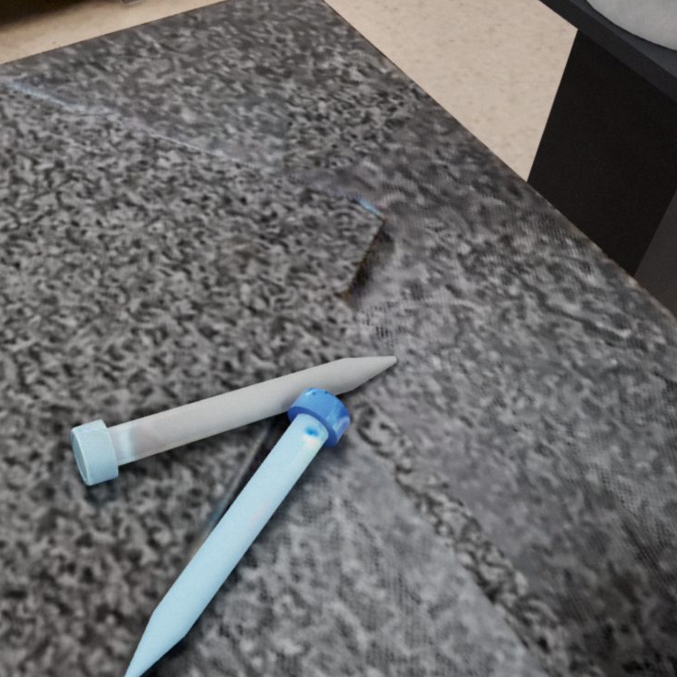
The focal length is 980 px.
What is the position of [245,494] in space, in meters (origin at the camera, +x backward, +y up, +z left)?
(-0.346, -0.055, 0.033)

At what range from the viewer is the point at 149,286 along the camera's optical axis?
0.42 m

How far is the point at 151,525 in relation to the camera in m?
0.35

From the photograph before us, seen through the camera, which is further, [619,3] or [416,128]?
[619,3]

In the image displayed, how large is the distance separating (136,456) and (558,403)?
0.559 ft

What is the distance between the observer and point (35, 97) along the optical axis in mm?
490

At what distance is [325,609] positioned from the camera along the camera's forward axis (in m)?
0.34

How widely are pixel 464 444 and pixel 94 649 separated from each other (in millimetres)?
157

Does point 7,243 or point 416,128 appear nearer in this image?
point 7,243

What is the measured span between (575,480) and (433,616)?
8.2cm

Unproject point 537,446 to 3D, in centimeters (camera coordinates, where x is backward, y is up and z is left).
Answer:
(-38.8, -4.2, -7.8)

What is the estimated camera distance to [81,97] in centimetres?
49.4

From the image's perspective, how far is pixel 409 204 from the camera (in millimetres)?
468

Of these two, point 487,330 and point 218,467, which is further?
point 487,330

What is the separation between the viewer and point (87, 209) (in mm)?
444

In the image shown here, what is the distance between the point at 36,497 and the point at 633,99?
1.522ft

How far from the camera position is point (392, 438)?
0.38 metres
